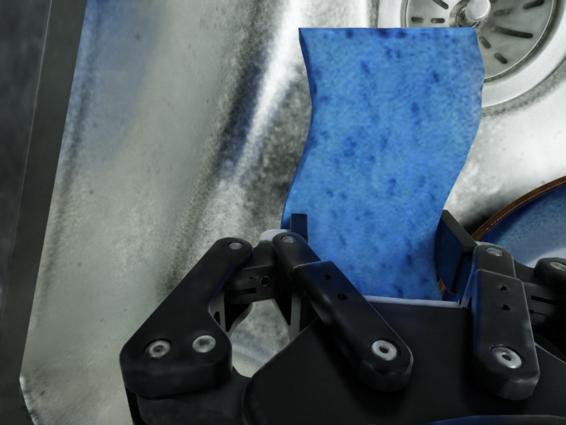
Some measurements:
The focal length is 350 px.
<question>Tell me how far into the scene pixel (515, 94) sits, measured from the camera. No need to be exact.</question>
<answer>I'd say 21 centimeters.</answer>
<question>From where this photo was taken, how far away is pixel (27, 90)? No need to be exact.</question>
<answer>The depth is 10 centimeters.</answer>
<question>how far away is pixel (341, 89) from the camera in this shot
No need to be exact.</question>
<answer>About 14 centimeters.</answer>
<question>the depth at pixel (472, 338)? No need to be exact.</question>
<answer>8 centimeters from the camera.</answer>
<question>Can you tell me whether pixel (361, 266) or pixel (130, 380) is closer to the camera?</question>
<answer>Looks like pixel (130, 380).</answer>
